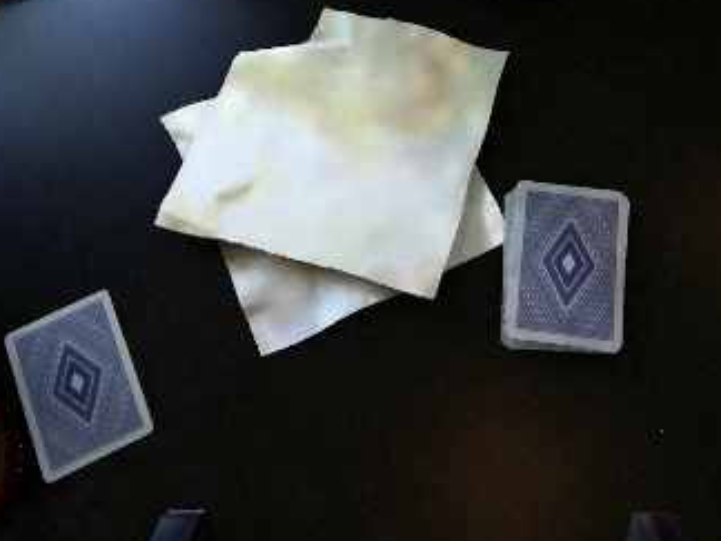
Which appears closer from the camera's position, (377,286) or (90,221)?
(377,286)

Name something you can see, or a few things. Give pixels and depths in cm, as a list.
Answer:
- loose napkins (361, 121): 28.7 cm
- playing card (67, 390): 31.1 cm

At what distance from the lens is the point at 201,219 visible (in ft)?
0.95

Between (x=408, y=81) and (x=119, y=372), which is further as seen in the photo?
(x=119, y=372)

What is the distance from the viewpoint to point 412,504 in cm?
27.2

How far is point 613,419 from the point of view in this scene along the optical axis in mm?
258

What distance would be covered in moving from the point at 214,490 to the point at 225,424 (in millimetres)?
34

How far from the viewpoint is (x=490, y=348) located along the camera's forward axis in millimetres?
274

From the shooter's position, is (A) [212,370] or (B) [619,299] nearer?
(B) [619,299]

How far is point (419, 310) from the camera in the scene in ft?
0.93

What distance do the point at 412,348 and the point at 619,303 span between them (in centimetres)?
11.9

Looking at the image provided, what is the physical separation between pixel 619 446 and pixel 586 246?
4.37 inches

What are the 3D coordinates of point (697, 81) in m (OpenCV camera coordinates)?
(0.217, -0.121, 0.269)

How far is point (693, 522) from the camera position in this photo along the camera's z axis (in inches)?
9.67

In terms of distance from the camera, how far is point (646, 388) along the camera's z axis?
25.6 cm

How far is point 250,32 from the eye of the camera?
0.32m

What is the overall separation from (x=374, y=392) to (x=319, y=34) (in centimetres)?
23.0

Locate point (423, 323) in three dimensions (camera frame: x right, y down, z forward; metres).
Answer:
(0.040, 0.030, 0.282)
